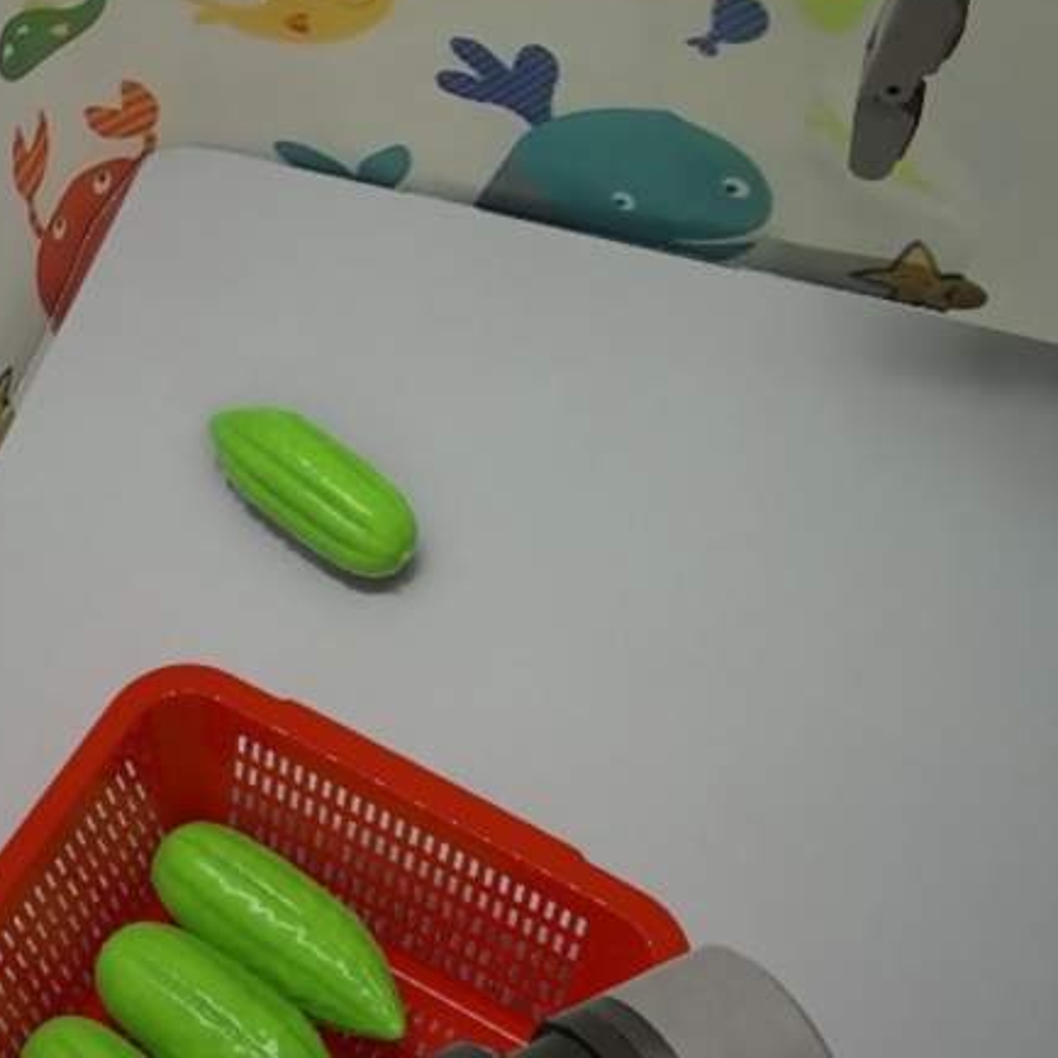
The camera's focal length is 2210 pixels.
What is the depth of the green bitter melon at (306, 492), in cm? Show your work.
True span: about 5.0 cm
Opposite edges: (281, 526), (343, 444)
Span in pixels = sqrt((343 - 281)^2 + (526 - 444)^2) = 103 px
Distance from the camera = focal length * true span / span in pixels = 2210 * 5.0 / 103 = 107.3 cm
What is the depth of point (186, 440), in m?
1.128
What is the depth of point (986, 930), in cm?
96.2
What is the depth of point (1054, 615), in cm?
105.1
